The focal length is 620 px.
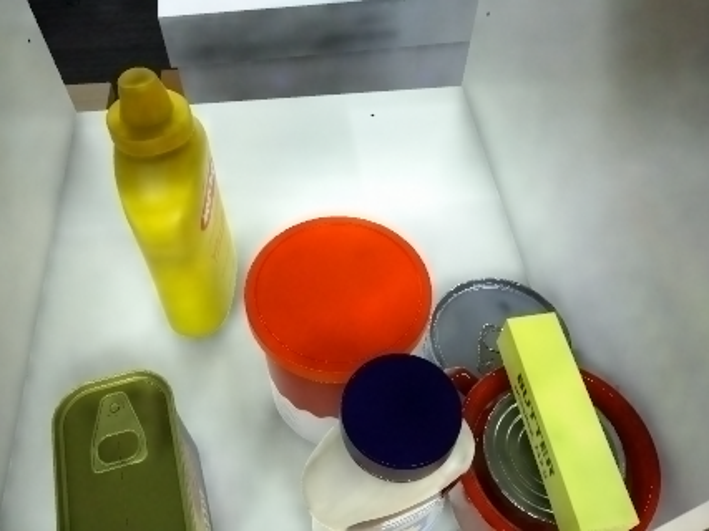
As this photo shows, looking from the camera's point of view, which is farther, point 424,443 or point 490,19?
point 490,19

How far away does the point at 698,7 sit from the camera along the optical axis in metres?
0.238

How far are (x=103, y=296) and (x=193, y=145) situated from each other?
16.6 cm

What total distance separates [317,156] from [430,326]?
193 mm

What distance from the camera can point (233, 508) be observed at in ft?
1.138

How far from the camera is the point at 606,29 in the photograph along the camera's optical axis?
0.305 meters

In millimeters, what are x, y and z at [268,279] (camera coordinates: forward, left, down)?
(298, 41, 7)

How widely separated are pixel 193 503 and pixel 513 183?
0.988ft

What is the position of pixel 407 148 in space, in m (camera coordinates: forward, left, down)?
(0.513, -0.044, -0.096)

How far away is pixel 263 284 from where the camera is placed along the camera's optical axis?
0.973 feet

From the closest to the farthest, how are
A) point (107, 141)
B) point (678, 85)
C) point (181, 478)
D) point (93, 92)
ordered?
1. point (678, 85)
2. point (181, 478)
3. point (107, 141)
4. point (93, 92)

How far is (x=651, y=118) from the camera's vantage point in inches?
10.82

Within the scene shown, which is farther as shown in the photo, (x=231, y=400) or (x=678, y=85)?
(x=231, y=400)

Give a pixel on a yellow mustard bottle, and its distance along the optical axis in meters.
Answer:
(181, 266), 0.341 meters

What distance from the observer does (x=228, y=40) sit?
2.674 feet

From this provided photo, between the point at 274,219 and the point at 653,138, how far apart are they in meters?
0.271

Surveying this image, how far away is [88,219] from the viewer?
462 millimetres

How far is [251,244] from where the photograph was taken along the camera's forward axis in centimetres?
45.2
